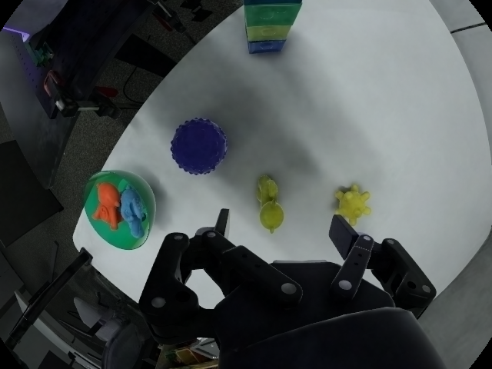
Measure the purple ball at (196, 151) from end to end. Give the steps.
Real span ~ 7.9 cm
Opposite edges: (188, 171), (210, 120)
Span in the image = sqrt((210 - 188)**2 + (171 - 120)**2) = 56 px
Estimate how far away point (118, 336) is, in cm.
83.6
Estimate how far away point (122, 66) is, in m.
0.821
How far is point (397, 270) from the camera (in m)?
0.087
